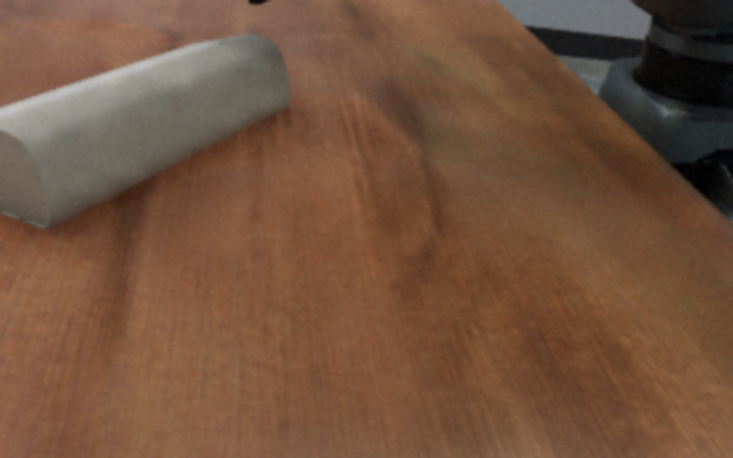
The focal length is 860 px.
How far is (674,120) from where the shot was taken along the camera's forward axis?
1.892 ft

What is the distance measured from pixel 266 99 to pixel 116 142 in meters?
0.10

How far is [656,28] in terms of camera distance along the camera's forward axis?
1.973 ft

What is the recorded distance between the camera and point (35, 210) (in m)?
0.31

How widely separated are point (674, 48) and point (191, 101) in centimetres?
37.0

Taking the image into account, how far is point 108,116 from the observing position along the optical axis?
331 millimetres

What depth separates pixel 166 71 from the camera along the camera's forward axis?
37.1 cm

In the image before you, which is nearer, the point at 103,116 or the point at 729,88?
the point at 103,116

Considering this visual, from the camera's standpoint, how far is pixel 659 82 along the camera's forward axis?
605 mm

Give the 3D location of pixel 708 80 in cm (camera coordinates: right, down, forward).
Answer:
(24.0, -10.5, 58.3)

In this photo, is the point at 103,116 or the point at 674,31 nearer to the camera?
the point at 103,116

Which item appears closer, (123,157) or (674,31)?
(123,157)

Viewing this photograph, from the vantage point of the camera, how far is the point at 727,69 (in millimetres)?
576

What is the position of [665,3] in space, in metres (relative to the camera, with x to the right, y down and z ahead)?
(0.196, -0.149, 0.549)

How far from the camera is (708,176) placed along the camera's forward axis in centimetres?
59.0

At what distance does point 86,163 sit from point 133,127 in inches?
1.14

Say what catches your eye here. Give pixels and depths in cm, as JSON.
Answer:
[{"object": "pale grey oblong block", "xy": [157, 101], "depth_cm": 35.4}]

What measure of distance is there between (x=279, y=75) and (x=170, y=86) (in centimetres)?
7.9
